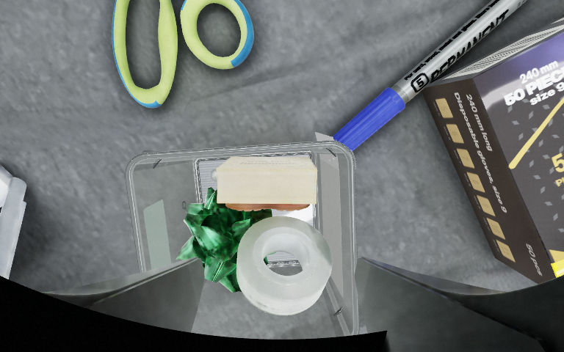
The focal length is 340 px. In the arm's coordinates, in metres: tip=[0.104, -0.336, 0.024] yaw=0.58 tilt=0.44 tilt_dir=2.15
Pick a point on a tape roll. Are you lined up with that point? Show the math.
Tape roll: pixel (283, 230)
Where the gripper would land: (280, 203)
Error right in the picture: about 0.003 m
Error up in the picture: about -0.009 m
Picture right, in the arm's axes = (cos(yaw), sin(yaw)) = (cos(0.58), sin(0.58)) = (0.836, 0.548)
Picture up, in the arm's axes = (-sin(yaw), cos(yaw)) = (-0.548, 0.836)
Move = error right * picture right + error up * picture up = 0.003 * (0.836, 0.548) + (-0.009) * (-0.548, 0.836) = (0.007, -0.006) m
New position = tip + move = (0.104, -0.336) + (0.007, -0.006) = (0.111, -0.342) m
Distance to move = sqrt(0.007^2 + (-0.006)^2) = 0.009 m
Lined up (within 0.02 m)? 0.009 < 0.02, so yes
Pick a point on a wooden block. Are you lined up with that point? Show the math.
Wooden block: pixel (275, 179)
Where the gripper would land: (280, 203)
Error right in the picture: about -0.002 m
Error up in the picture: about 0.026 m
Picture right, in the arm's axes = (cos(yaw), sin(yaw)) = (cos(0.58), sin(0.58)) = (0.836, 0.548)
Picture up, in the arm's axes = (-sin(yaw), cos(yaw)) = (-0.548, 0.836)
Move = error right * picture right + error up * picture up = -0.002 * (0.836, 0.548) + 0.026 * (-0.548, 0.836) = (-0.016, 0.021) m
New position = tip + move = (0.104, -0.336) + (-0.016, 0.021) = (0.088, -0.315) m
Distance to move = sqrt((-0.016)^2 + 0.021^2) = 0.026 m
Lined up (within 0.02 m)? 0.026 >= 0.02, so no
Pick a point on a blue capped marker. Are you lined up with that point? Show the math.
Blue capped marker: pixel (446, 58)
Where the gripper would land: (280, 203)
Error right in the picture: about 0.098 m
Error up in the picture: about 0.091 m
Picture right, in the arm's axes = (cos(yaw), sin(yaw)) = (cos(0.58), sin(0.58)) = (0.836, 0.548)
Picture up, in the arm's axes = (-sin(yaw), cos(yaw)) = (-0.548, 0.836)
Move = error right * picture right + error up * picture up = 0.098 * (0.836, 0.548) + 0.091 * (-0.548, 0.836) = (0.032, 0.130) m
New position = tip + move = (0.104, -0.336) + (0.032, 0.130) = (0.136, -0.206) m
Distance to move = sqrt(0.032^2 + 0.130^2) = 0.134 m
Lined up (within 0.02 m)? 0.134 >= 0.02, so no
